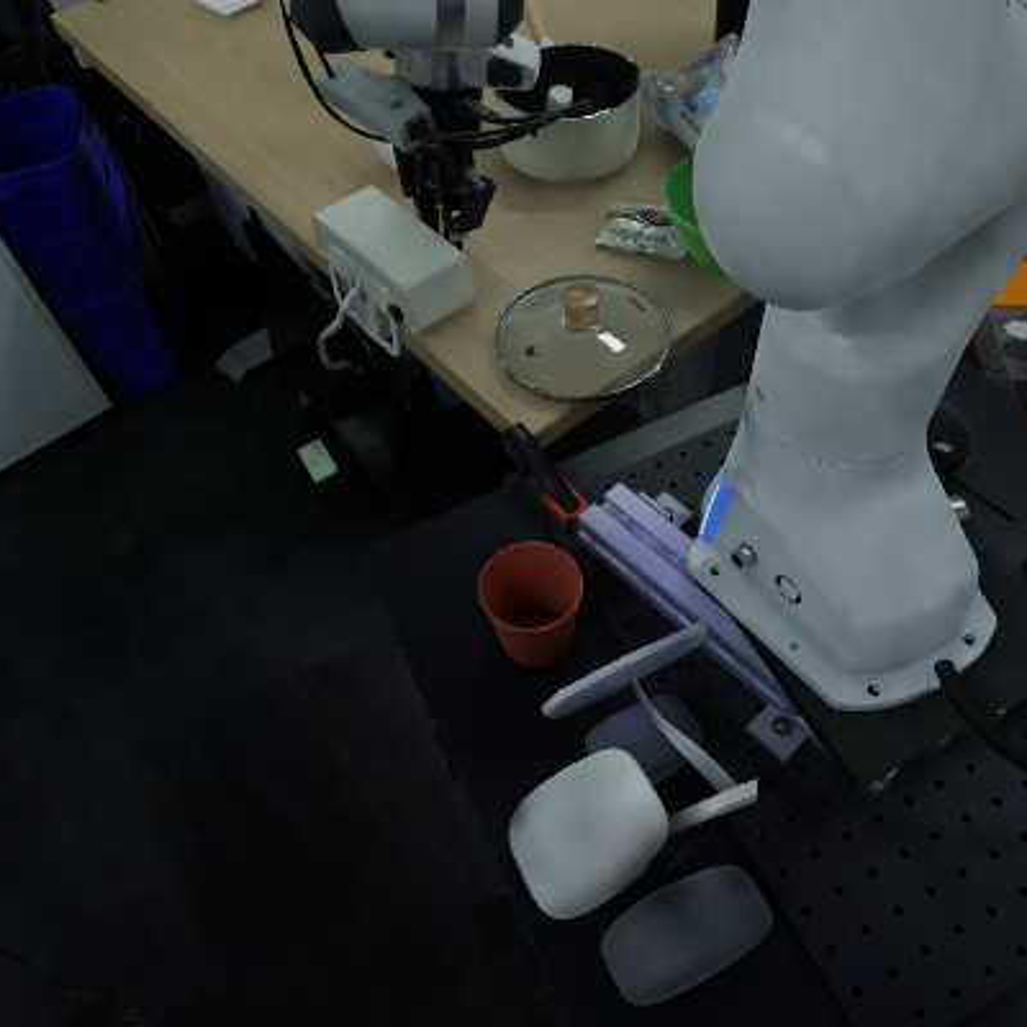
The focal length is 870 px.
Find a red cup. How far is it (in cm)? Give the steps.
Location: (543, 604)
Opposite edges: (530, 542), (530, 666)
Size in the image = 666 - 542 = 124 px
True size ~ 9.6 cm
Depth = focal length * true size / size in the image = 870 * 9.6 / 124 = 67.4 cm
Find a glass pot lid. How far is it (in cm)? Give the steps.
Location: (622, 342)
Opposite edges: (492, 340), (672, 340)
Size in the image = 672 - 492 = 180 px
True size ~ 17.0 cm
Depth = focal length * true size / size in the image = 870 * 17.0 / 180 = 82.2 cm
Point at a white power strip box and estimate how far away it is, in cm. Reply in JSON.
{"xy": [365, 258], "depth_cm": 85.6}
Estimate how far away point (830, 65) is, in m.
0.319
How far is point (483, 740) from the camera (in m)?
0.650
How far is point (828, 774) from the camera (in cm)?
60.3
